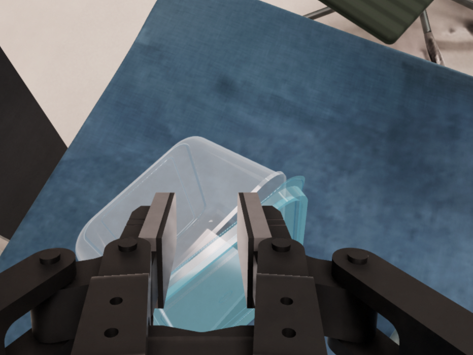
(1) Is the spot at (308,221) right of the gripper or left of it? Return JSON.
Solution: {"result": "right"}
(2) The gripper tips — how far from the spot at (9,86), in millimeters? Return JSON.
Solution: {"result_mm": 362}
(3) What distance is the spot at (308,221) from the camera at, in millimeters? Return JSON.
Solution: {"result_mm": 337}
